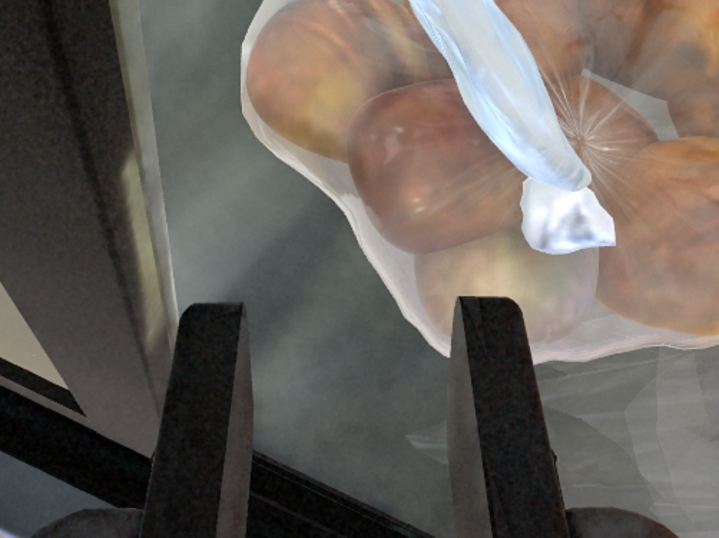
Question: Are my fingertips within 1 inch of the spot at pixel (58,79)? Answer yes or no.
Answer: no

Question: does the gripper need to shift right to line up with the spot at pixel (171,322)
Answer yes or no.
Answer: no

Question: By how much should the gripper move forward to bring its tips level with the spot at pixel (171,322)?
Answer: approximately 3.2 inches

